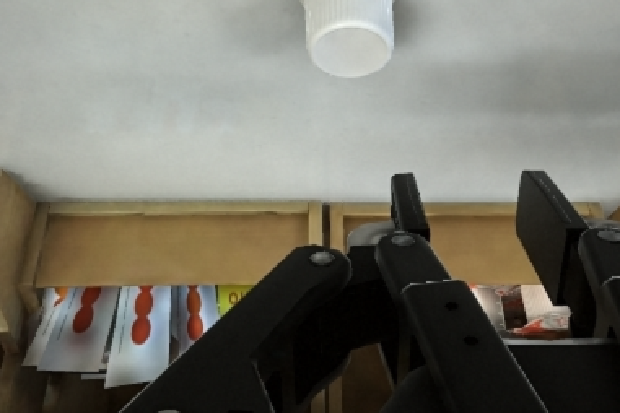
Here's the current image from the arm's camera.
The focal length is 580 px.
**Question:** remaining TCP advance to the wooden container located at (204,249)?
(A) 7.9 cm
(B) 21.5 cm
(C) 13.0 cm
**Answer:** C

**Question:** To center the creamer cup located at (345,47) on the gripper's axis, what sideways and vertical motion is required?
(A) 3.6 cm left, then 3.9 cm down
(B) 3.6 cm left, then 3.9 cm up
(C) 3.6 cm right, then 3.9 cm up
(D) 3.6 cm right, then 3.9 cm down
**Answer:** B

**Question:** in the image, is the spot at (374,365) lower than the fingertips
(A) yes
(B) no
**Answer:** A

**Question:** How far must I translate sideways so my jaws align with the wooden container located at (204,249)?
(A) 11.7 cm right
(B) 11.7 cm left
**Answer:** B

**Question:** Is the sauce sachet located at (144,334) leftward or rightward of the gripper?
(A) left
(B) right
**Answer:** A

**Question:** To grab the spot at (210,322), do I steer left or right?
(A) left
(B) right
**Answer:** A

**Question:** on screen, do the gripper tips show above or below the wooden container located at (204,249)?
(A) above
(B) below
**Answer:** A

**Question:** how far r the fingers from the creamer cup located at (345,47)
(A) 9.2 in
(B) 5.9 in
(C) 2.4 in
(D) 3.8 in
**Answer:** C

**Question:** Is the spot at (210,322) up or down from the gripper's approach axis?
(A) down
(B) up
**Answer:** A

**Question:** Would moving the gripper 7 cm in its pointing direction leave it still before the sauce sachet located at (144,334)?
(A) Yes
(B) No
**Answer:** A

